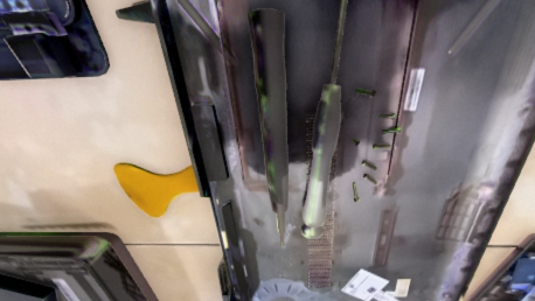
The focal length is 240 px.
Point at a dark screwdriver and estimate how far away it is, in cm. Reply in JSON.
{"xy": [269, 62], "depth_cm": 11.9}
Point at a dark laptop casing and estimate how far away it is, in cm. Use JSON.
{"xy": [132, 268], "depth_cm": 23.2}
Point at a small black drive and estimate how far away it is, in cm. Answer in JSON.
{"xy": [26, 296], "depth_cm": 20.7}
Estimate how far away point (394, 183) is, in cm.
17.2
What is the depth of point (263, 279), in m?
0.22
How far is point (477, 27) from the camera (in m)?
0.13
